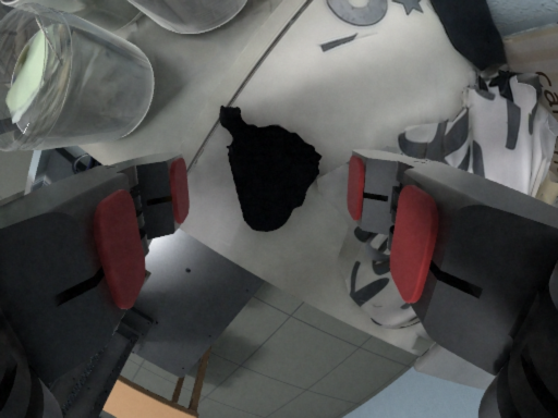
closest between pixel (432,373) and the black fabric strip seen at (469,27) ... The black fabric strip seen at (469,27).
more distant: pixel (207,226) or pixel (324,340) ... Pixel (324,340).
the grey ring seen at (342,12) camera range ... 15.5 centimeters.
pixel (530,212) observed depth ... 4.0 centimeters.
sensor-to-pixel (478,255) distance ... 4.8 centimeters.
